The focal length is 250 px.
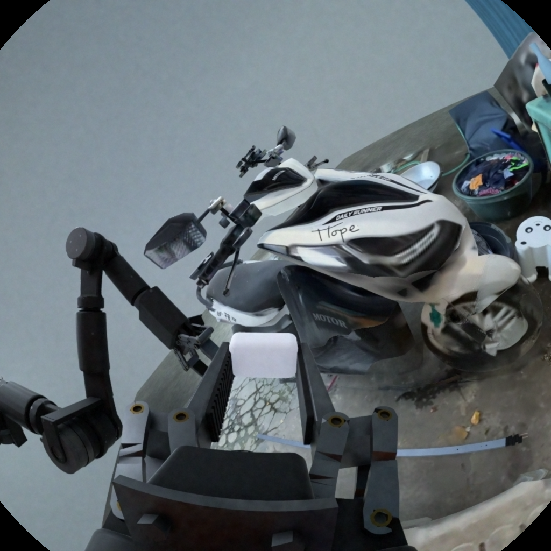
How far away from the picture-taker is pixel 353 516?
0.135 ft

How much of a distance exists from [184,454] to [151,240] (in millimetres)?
492

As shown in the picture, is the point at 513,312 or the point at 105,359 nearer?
the point at 105,359

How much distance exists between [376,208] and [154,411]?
0.46 meters

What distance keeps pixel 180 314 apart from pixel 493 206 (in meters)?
1.42

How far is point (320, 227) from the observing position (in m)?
0.47

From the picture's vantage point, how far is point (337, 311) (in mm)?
547

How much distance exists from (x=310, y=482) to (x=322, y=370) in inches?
40.94

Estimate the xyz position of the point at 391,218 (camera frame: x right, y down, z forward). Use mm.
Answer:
(210, -102, 401)

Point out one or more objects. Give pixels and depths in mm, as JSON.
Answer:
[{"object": "long blue-grey strip", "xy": [485, 445], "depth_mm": 415}, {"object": "white scooter", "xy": [343, 275], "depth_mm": 467}, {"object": "green basin", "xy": [518, 203], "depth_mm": 767}]

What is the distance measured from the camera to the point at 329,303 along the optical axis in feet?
1.80

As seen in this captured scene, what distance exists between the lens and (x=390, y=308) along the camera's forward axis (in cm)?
47.9

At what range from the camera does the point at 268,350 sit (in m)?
0.14

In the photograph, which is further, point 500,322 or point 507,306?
point 500,322

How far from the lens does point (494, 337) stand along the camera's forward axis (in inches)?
19.30

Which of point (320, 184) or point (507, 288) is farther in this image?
point (320, 184)

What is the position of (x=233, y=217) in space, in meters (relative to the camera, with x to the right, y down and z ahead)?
(-0.088, -0.123, 0.501)

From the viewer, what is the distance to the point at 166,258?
48.1 cm
